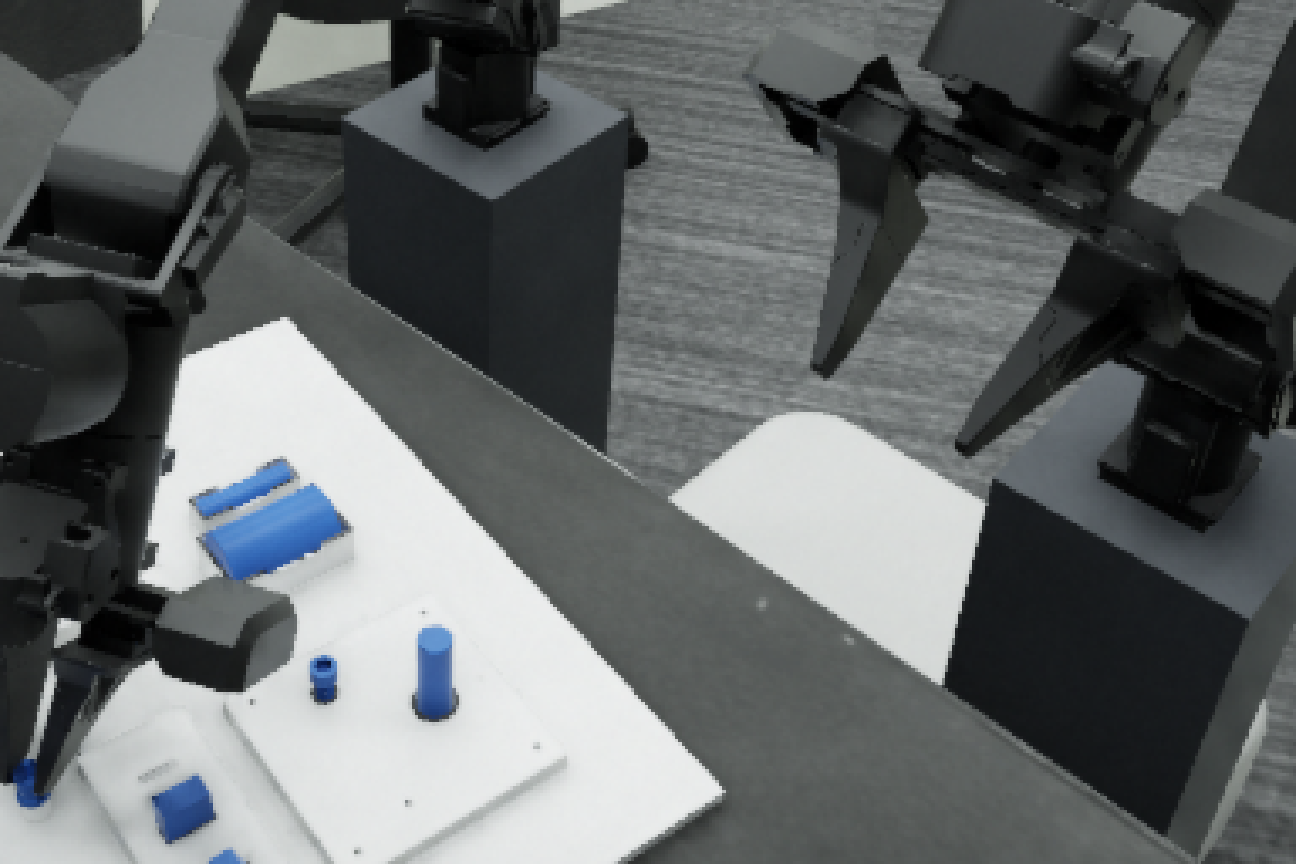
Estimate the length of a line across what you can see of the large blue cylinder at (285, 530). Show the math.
Actual span ≈ 6.0 cm
Edges: (219, 561), (333, 508)
Span in pixels = √((333 − 219)² + (561 − 508)²) = 126 px
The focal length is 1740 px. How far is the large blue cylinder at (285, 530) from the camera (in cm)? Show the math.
Distance from the camera = focal length × actual span ÷ span in pixels = 1740 × 6.0 ÷ 126 = 82.9 cm
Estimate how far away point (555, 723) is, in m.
0.78
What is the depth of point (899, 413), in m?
2.05
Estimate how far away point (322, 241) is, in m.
2.30
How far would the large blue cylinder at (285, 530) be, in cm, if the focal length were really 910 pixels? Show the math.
Distance from the camera = focal length × actual span ÷ span in pixels = 910 × 6.0 ÷ 126 = 43.3 cm
